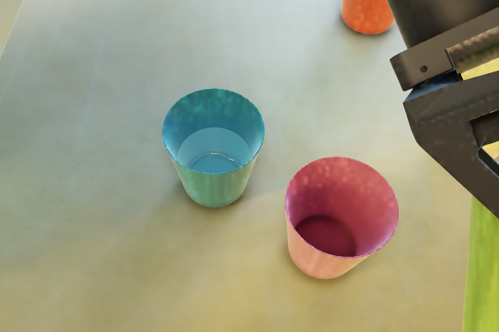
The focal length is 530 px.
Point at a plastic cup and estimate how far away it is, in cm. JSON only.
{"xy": [331, 212], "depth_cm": 42.9}
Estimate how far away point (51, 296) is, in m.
0.415
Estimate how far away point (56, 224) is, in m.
0.445
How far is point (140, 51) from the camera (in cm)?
53.6
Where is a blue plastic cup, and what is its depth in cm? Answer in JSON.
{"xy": [220, 120], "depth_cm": 43.4}
